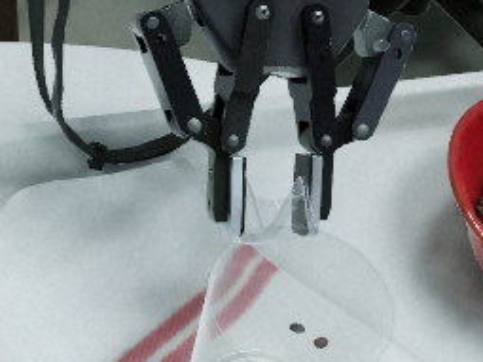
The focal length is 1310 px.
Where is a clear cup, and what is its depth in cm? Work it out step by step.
Pixel: (279, 275)
Edges: (206, 289), (389, 289)
Size in the image = 389 - 206 = 183 px
Real size: about 7.9 cm
Depth = focal length * real size / size in the image = 1310 * 7.9 / 183 = 56.6 cm
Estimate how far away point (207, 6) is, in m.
0.583
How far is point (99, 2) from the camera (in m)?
1.888
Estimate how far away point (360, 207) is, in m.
0.744
